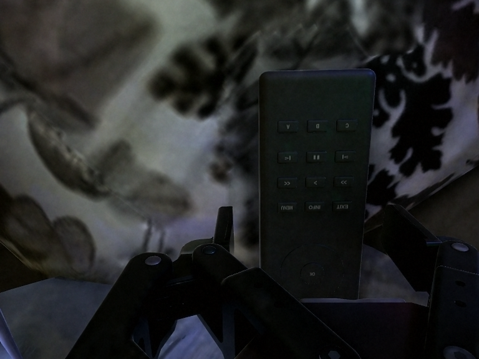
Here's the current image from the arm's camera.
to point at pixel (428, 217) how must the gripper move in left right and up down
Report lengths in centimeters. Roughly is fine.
right: 8 cm / down: 1 cm
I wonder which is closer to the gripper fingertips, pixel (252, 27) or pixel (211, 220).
pixel (211, 220)
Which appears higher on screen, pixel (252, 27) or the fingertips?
pixel (252, 27)
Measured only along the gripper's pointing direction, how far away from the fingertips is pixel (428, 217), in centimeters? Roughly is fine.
3 cm
